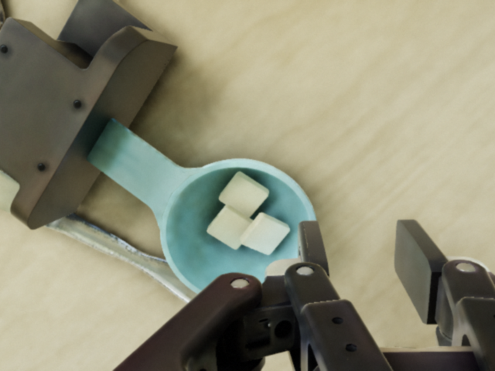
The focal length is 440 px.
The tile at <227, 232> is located 7 cm from the end effector's fingertips.
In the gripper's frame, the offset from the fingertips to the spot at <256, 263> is 4 cm to the left, 4 cm down and 5 cm forward.
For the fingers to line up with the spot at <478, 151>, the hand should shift 7 cm to the right.
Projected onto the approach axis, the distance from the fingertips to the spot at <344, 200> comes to 6 cm.
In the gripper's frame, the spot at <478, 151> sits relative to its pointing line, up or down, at 2 cm up.
